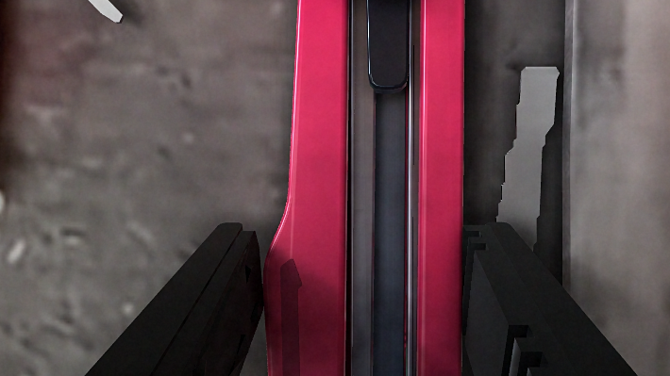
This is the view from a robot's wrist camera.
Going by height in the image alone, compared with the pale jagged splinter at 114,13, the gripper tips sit lower.
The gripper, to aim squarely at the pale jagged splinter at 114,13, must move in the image up.
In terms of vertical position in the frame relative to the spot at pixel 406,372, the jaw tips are further up.
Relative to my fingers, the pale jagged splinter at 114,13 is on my left.
